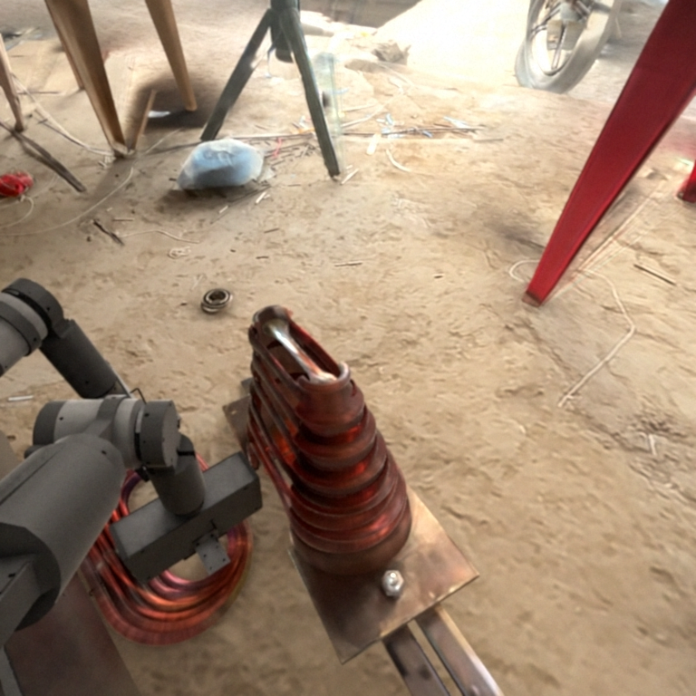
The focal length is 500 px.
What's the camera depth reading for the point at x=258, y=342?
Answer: 56.3 cm.
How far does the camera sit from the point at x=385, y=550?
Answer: 54.3 cm.
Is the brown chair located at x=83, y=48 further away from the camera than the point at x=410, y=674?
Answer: Yes.
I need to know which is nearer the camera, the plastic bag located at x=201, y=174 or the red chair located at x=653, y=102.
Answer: The red chair.
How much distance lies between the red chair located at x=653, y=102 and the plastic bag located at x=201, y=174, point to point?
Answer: 96.8 cm.
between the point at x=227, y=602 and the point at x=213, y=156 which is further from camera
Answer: The point at x=213, y=156.
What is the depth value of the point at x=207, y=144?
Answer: 126.1 cm.
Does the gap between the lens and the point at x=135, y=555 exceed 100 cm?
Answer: No.
